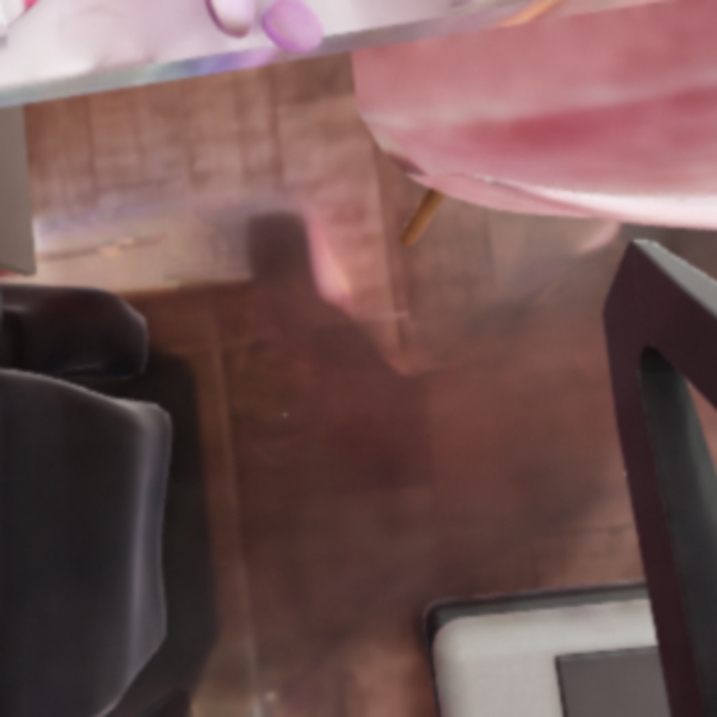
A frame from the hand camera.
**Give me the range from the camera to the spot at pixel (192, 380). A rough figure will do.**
48 inches

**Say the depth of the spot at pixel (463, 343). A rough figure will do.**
47 inches

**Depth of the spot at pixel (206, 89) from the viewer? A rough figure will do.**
49 inches

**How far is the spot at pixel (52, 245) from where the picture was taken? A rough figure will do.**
49 inches

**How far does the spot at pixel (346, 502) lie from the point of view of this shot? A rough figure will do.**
47 inches

